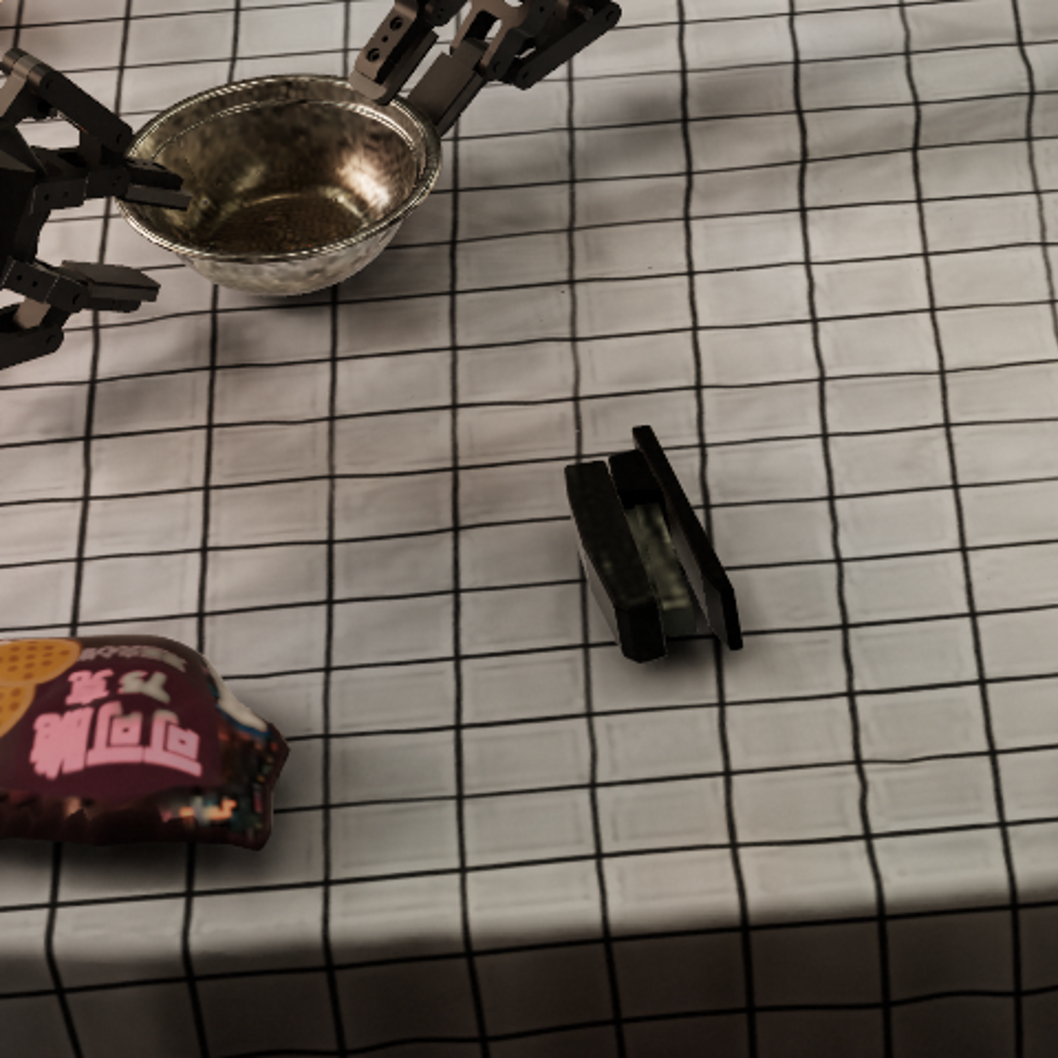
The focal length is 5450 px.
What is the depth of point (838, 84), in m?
2.303
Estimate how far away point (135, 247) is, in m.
2.235
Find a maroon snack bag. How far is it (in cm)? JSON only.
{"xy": [67, 713], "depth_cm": 195.1}
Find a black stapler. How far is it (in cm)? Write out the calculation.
Position in the image: (642, 594)
Edges: (591, 586), (702, 530)
Apparent size = sqrt((702 - 591)**2 + (586 - 530)**2) = 124 px
Real size ~ 4.8 cm
Distance from the camera = focal length * real size / apparent size = 5450 * 4.8 / 124 = 211.0 cm
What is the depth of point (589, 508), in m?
2.039
